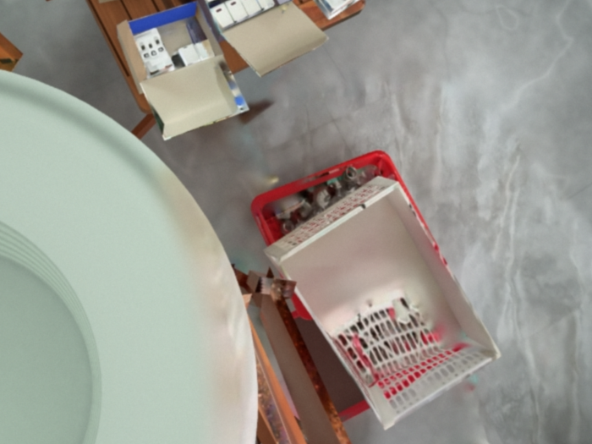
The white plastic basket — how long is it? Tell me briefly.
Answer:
Around 1.5 feet long.
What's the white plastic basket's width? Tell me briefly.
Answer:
0.9 feet or so.
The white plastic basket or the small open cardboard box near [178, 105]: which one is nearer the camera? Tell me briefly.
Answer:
The small open cardboard box is the nearer one.
